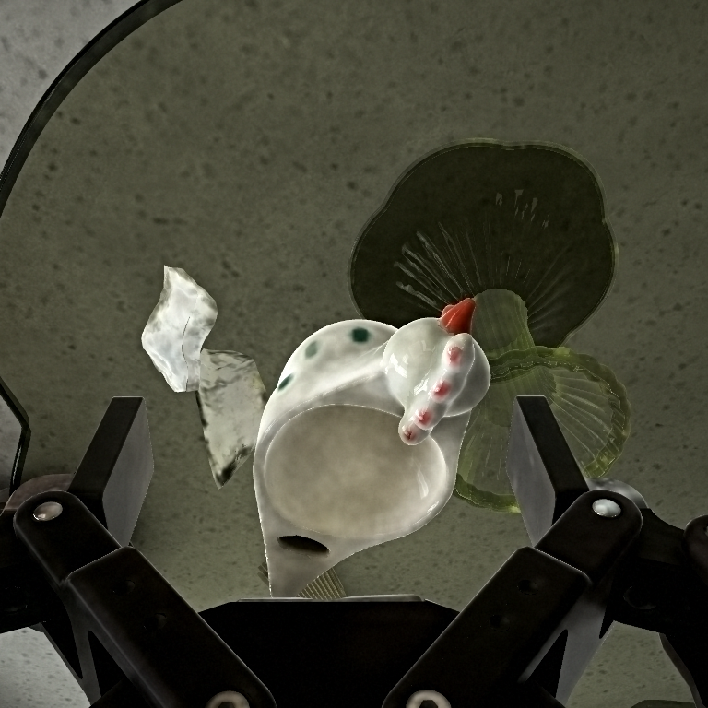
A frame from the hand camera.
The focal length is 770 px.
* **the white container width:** 5.0 cm.
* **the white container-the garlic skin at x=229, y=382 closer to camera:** The white container.
